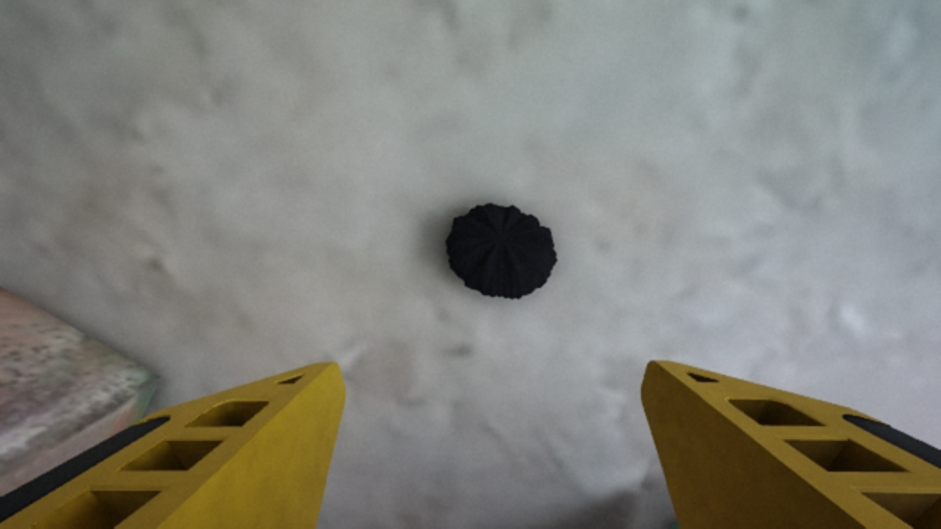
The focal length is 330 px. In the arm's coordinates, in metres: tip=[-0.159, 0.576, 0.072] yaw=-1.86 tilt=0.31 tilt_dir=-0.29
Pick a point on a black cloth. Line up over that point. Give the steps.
Black cloth: pixel (497, 257)
Where the gripper would land: (486, 291)
Offset right in the picture ≈ 0.006 m
Offset up in the picture ≈ 0.018 m
Picture right, in the arm's axes = (cos(yaw), sin(yaw)) = (cos(-1.86), sin(-1.86)) = (-0.285, -0.958)
Picture up, in the arm's axes = (-sin(yaw), cos(yaw)) = (0.958, -0.285)
Move = offset right × picture right + offset up × picture up = 0.006 × (-0.285, -0.958) + 0.018 × (0.958, -0.285) = (0.016, -0.011) m
Goal = tip + move = (-0.159, 0.576) + (0.016, -0.011) = (-0.143, 0.565) m
Length of the move = √(0.016² + (-0.011)²) = 0.019 m
Lined up before moving (within 0.02 m)? 0.019 < 0.02, so yes
